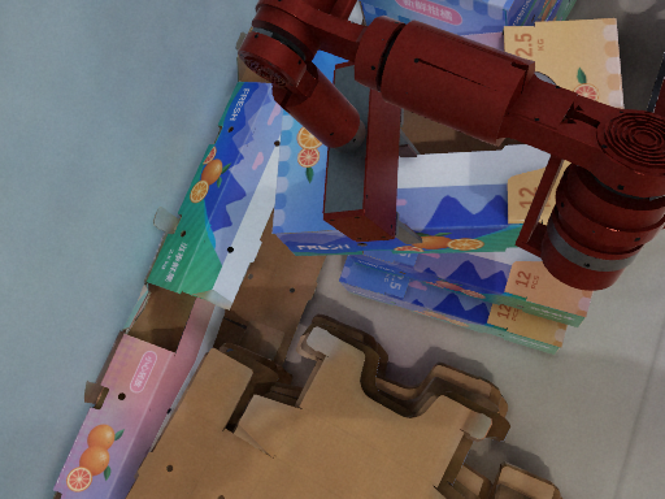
Question: Tell me how far it is between point x=298, y=282 and the cardboard at pixel x=331, y=439. Use m. Number only.
Answer: 0.355

Question: Camera-to-cardboard at pixel x=331, y=439 range? Use m. Number only.
Answer: 1.014

Question: Work out whether point x=327, y=215 or point x=298, y=282 is the more distant one.
Answer: point x=298, y=282

